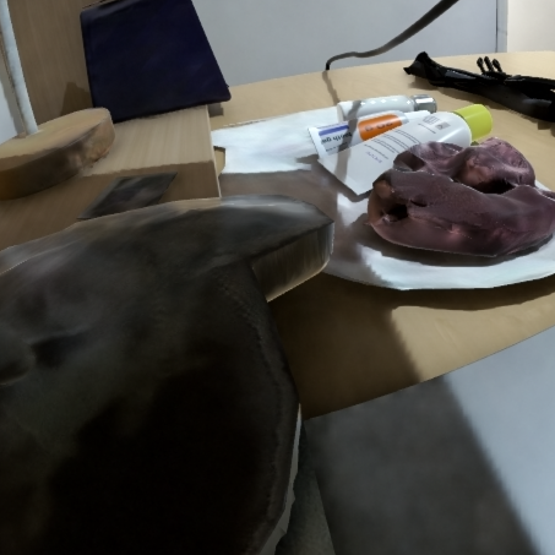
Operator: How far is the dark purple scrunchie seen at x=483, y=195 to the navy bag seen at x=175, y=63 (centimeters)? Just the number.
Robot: 31.6
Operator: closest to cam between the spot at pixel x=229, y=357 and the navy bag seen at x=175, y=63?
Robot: spot at pixel x=229, y=357
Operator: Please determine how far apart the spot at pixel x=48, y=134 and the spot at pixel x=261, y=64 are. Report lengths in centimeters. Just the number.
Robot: 97.9
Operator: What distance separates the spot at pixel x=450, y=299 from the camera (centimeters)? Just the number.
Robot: 15.8
